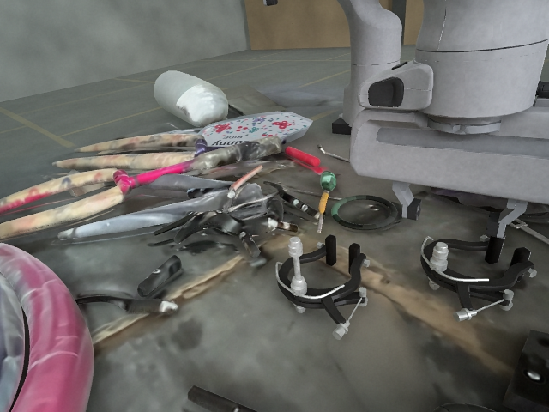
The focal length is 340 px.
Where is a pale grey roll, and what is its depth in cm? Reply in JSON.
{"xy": [192, 103], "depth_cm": 95.8}
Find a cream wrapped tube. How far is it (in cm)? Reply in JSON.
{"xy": [154, 160], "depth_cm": 71.0}
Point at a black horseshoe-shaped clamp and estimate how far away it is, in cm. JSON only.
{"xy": [429, 255], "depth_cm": 39.7}
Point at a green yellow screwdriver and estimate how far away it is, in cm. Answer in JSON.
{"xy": [328, 184], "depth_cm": 59.6}
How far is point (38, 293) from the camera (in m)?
0.387
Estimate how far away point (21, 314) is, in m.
0.386
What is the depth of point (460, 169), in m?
0.295
